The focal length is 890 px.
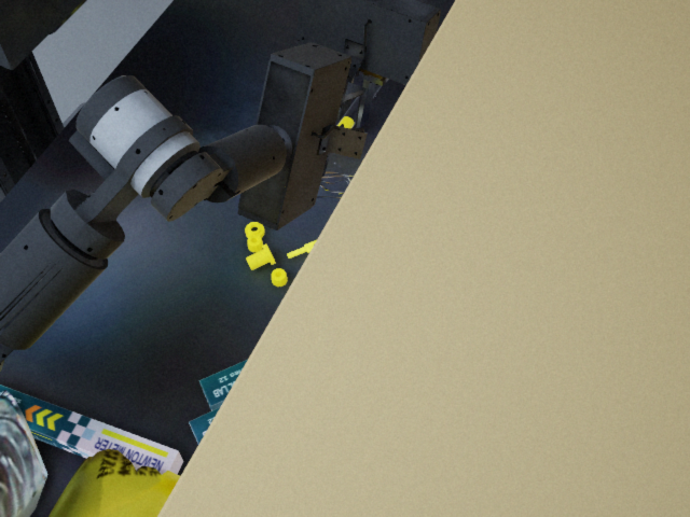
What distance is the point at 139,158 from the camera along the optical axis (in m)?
0.644

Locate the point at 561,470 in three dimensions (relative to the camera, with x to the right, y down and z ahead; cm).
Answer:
(8.5, 8.3, 34.8)

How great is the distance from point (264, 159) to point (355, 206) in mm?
328

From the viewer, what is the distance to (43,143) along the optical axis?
4.601 ft

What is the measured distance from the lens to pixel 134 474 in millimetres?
842

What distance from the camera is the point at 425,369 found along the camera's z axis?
0.372m

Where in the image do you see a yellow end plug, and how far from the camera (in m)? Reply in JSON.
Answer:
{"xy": [266, 255], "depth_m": 1.005}

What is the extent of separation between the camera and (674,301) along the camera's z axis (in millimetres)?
389

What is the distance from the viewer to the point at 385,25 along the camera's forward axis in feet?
3.244

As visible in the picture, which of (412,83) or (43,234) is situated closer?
(412,83)

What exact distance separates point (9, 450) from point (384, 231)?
598 mm

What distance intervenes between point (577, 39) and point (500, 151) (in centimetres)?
9.1

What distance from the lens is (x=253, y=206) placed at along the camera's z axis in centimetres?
82.5

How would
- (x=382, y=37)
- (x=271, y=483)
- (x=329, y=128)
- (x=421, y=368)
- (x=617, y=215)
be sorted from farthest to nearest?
(x=382, y=37)
(x=329, y=128)
(x=617, y=215)
(x=421, y=368)
(x=271, y=483)

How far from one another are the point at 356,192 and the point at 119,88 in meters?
0.301

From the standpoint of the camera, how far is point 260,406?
365mm

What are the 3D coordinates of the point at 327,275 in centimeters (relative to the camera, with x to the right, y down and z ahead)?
(-0.8, 0.7, 39.9)

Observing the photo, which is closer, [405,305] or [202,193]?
[405,305]
